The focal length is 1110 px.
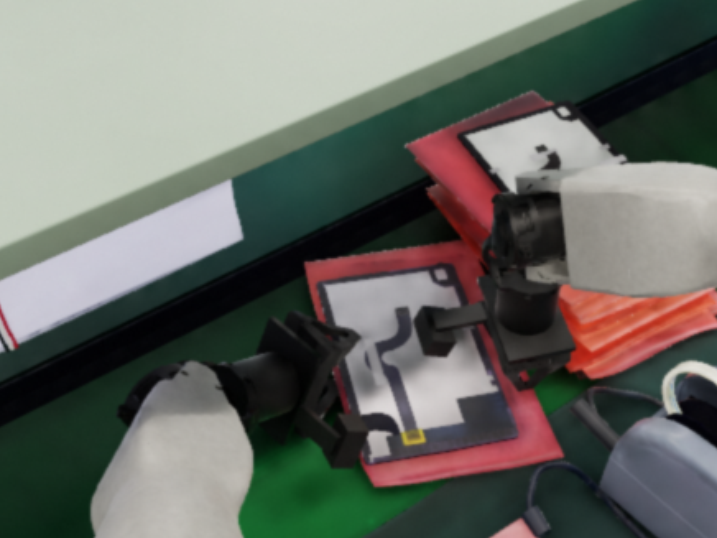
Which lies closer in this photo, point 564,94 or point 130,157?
point 130,157

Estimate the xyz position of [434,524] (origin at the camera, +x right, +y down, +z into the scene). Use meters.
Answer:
(0.069, 0.231, 1.005)

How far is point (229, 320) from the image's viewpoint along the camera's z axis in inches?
45.99

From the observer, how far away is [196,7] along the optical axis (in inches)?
26.48

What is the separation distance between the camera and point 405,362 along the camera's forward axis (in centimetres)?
111.4

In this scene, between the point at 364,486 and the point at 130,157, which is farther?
the point at 364,486

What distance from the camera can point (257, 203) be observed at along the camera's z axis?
1286mm

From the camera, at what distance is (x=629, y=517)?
1.009m

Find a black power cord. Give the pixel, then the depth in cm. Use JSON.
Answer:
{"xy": [536, 528], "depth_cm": 95.6}

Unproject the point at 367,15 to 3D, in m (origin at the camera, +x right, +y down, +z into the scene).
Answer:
(0.006, -0.152, 0.669)

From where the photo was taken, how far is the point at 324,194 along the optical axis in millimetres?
1296

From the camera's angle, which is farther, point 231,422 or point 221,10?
point 231,422

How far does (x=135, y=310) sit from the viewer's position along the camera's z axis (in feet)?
3.861

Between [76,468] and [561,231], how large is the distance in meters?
0.497

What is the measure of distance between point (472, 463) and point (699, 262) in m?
0.322

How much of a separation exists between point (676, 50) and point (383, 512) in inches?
32.07

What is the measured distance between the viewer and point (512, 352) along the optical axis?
1010 millimetres

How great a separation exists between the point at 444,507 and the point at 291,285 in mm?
311
